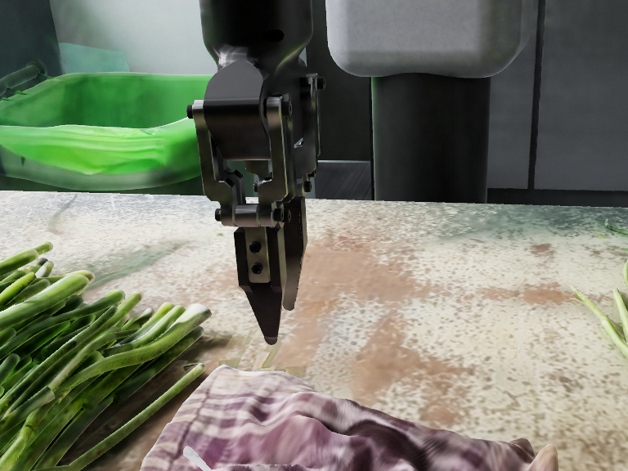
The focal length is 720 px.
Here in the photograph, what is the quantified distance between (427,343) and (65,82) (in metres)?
1.261

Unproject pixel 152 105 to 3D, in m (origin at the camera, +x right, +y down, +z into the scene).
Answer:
(-0.336, -0.269, 1.484)

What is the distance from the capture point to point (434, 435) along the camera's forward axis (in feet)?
1.020

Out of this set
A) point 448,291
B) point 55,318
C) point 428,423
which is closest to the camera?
point 428,423

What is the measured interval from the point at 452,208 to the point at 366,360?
24.9cm

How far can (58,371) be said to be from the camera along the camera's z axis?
1.164ft

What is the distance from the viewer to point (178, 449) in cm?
33.9

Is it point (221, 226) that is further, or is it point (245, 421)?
point (221, 226)

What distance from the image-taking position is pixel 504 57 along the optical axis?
69.7 centimetres

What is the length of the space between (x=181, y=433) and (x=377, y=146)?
51.7 cm

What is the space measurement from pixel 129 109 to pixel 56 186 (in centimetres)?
38.1

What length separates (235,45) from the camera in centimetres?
29.6

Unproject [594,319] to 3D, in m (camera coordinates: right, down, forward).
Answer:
(0.169, 0.050, 0.434)

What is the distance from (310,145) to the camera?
0.353 metres

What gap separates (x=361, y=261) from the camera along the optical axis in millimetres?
529

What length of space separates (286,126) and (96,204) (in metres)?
0.431

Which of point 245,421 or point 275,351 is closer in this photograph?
point 245,421

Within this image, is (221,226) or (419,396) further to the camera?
(221,226)

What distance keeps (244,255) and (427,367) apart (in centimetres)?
13.6

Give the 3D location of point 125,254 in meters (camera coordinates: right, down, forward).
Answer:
(-0.149, 0.015, 0.566)

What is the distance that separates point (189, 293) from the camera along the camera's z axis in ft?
1.626

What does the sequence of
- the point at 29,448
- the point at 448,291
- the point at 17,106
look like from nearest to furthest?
1. the point at 29,448
2. the point at 448,291
3. the point at 17,106

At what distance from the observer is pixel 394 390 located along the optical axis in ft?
1.240
